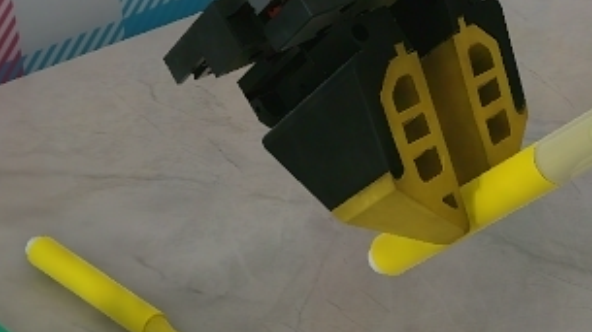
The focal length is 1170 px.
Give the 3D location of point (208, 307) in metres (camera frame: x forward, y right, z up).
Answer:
(0.564, -0.041, -0.068)

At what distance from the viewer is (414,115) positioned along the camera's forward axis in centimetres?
35.2

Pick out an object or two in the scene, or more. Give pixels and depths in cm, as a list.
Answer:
- yellow marker [505, 185]: 34.9 cm

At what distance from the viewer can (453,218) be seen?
361 millimetres

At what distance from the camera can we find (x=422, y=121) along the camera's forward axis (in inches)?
14.07

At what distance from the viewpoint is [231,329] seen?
1.800 ft

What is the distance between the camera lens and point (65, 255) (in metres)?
0.581

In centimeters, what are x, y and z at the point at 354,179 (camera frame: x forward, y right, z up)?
(35.9, 1.8, -0.4)

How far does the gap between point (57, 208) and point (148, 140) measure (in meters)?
0.083

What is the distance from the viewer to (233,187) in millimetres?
657

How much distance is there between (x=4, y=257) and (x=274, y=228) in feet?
0.450

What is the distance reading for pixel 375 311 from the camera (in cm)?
55.3

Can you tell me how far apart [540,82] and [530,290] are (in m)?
0.226

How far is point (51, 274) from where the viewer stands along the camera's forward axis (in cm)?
58.3

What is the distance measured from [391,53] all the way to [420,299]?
23.5 centimetres
